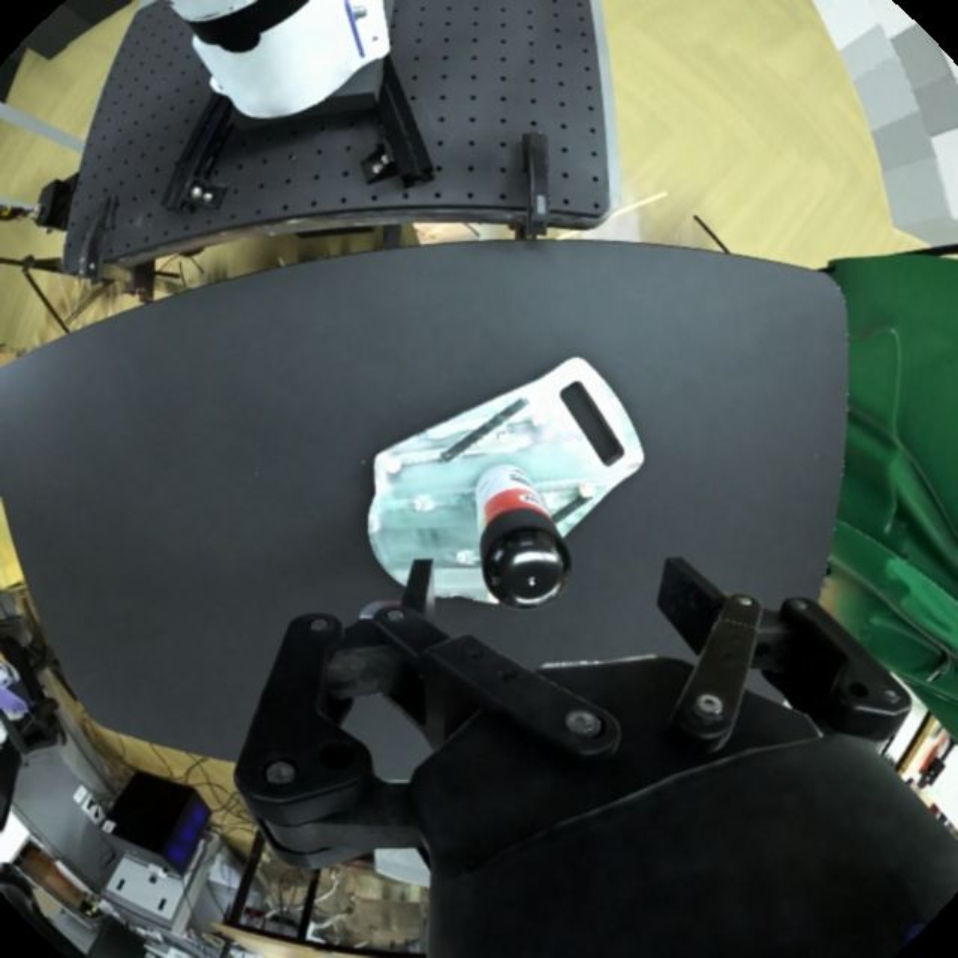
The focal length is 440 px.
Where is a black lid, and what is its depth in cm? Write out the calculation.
Pixel: (532, 547)
Edges: (483, 579), (564, 539)
Apparent size = √((564 - 483)² + (579 - 539)²) = 90 px
Physical size ≈ 5.0 cm
Depth = focal length · physical size / apparent size = 440 · 5.0 / 90 = 24.4 cm
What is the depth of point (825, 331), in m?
0.40
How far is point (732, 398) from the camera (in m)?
0.41
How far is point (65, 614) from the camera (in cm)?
46.4
